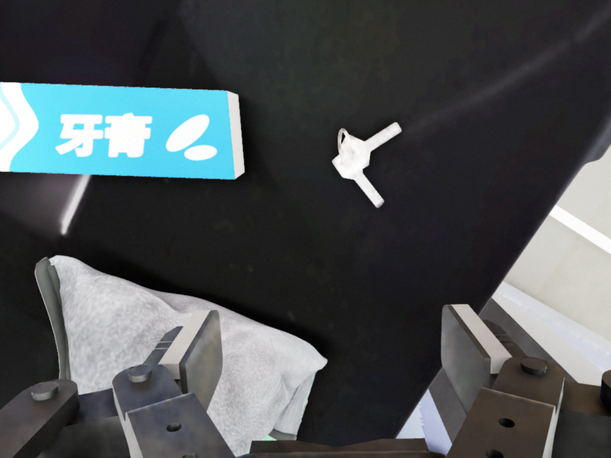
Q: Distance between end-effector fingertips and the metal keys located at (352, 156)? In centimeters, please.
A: approx. 18.7 centimeters
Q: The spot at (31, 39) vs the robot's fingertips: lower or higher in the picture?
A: higher
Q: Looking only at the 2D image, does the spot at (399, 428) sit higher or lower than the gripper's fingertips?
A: lower
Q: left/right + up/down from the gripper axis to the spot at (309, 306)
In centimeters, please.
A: 1.0 centimeters to the left, 6.4 centimeters down
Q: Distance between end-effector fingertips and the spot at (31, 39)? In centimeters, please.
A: approx. 29.0 centimeters
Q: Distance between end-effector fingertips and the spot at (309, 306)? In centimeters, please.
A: approx. 19.7 centimeters
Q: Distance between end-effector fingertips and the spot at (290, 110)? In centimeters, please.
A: approx. 20.1 centimeters
